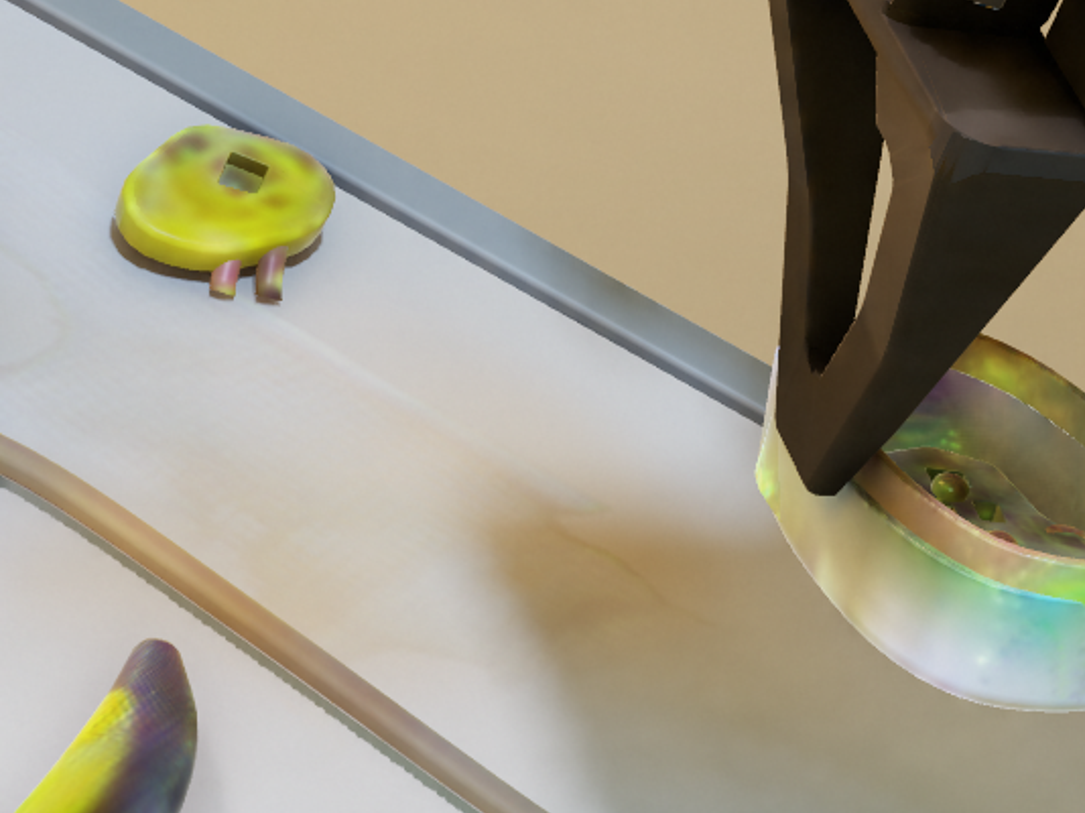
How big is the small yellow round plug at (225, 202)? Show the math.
Real span ≈ 2.8 cm
Edge pixels: (142, 160), (308, 245)
Span in pixels = √((308 − 142)² + (245 − 160)²) = 186 px
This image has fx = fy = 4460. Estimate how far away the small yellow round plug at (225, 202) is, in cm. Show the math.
Distance from the camera = focal length × real span / span in pixels = 4460 × 2.8 / 186 = 67.1 cm
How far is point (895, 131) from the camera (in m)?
0.489
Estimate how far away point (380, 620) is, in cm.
62.1
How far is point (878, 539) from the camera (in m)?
0.532
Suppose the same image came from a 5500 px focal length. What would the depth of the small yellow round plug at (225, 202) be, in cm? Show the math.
Distance from the camera = focal length × real span / span in pixels = 5500 × 2.8 / 186 = 82.8 cm
